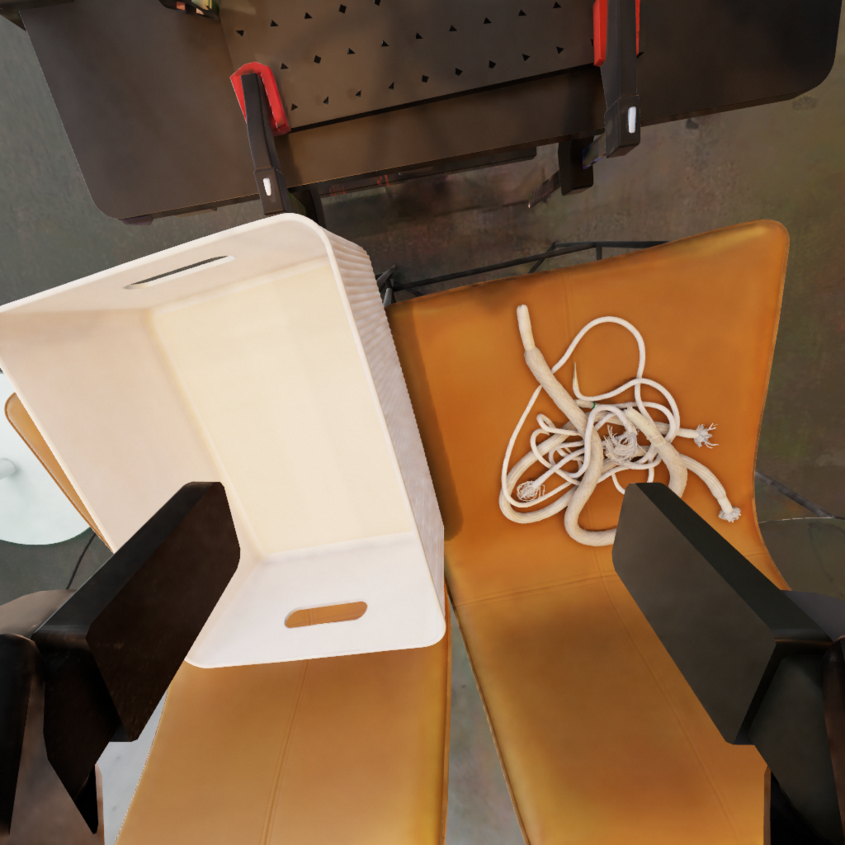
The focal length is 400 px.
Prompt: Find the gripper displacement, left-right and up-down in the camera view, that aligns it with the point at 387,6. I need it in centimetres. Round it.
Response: left: 3 centimeters and up: 22 centimeters

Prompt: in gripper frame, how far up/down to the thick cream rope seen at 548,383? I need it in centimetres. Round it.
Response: down: 8 centimeters

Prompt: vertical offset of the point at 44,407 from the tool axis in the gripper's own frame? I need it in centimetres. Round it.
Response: down: 6 centimeters

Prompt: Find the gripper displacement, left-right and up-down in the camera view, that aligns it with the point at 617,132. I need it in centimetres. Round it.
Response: right: 14 centimeters and up: 13 centimeters

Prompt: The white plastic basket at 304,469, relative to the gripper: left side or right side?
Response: left

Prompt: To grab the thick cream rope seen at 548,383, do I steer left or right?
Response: right

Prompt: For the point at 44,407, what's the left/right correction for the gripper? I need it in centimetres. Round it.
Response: left: 32 centimeters

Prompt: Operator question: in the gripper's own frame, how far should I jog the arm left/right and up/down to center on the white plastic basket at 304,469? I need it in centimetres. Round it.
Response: left: 15 centimeters and down: 19 centimeters

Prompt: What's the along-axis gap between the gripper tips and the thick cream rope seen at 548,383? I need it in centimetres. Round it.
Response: ~37 centimeters

